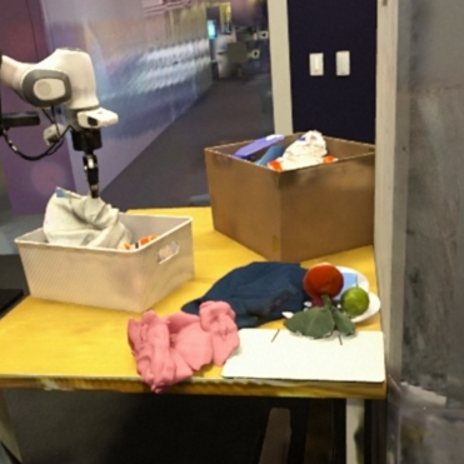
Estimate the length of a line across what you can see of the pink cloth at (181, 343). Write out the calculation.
Actual size ≈ 21.3 cm
Edge pixels: (135, 358), (236, 327)
Size in pixels = √((236 − 135)² + (358 − 327)²) = 106 px
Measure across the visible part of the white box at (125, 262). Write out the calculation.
Actual size ≈ 44.1 cm
Edge pixels: (22, 262), (193, 262)
Size in pixels = 193 − 22 = 171 px
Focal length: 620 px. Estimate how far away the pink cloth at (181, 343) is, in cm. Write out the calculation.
Depth = focal length × actual size / size in pixels = 620 × 21.3 / 106 = 124.6 cm
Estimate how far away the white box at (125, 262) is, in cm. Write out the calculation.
Depth = focal length × actual size / size in pixels = 620 × 44.1 / 171 = 159.9 cm
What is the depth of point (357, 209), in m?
1.73
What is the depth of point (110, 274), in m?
1.48
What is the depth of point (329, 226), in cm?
171.5
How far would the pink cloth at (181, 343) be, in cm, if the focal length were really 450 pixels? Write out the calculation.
Depth = focal length × actual size / size in pixels = 450 × 21.3 / 106 = 90.4 cm
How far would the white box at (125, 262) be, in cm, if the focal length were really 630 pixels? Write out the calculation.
Depth = focal length × actual size / size in pixels = 630 × 44.1 / 171 = 162.5 cm
